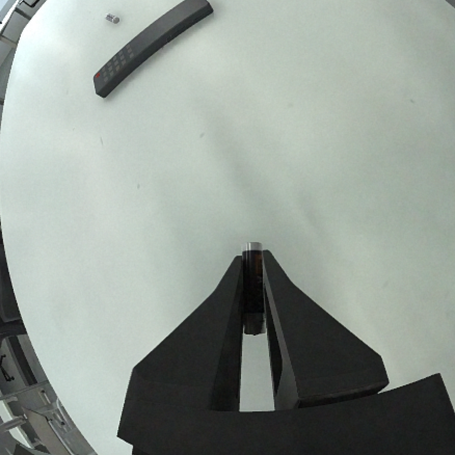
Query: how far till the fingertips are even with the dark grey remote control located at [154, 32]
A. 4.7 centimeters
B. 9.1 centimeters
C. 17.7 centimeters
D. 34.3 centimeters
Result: C
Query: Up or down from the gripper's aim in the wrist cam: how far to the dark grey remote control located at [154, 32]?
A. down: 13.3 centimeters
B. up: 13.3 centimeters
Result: B
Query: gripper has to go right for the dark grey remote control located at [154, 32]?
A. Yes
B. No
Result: B
